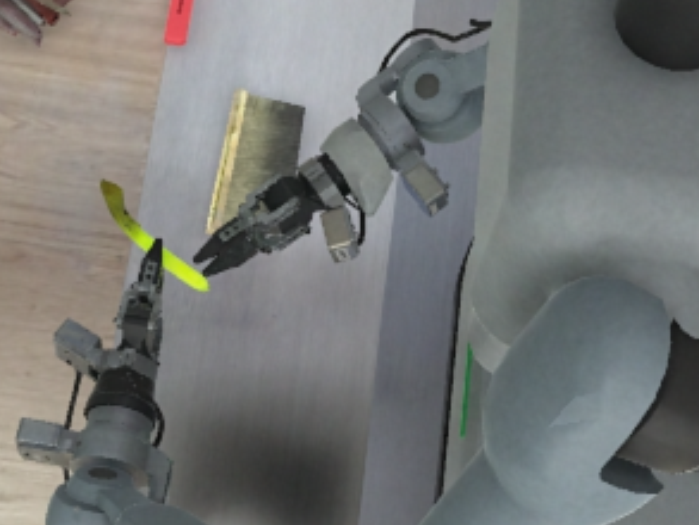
> Need depth of pixel 590,411 from the camera.
That's 83 centimeters.
> From this vantage point, how far off is pixel 504,440?
87 centimeters from the camera.
> Depth estimate for pixel 631,306, please.
About 83 centimeters from the camera.
> Could you estimate how far pixel 246,149 is from the camera?
177 centimeters from the camera.
> Find the depth of pixel 542,144.
Somewhere near 88 centimeters.
> Camera-to-pixel 134,380 range?
Approximately 135 centimeters.
> distance camera pixel 132,523
120 centimeters or so.
> Length of the straight line joining pixel 504,440 and pixel 134,380?
Close to 57 centimeters.
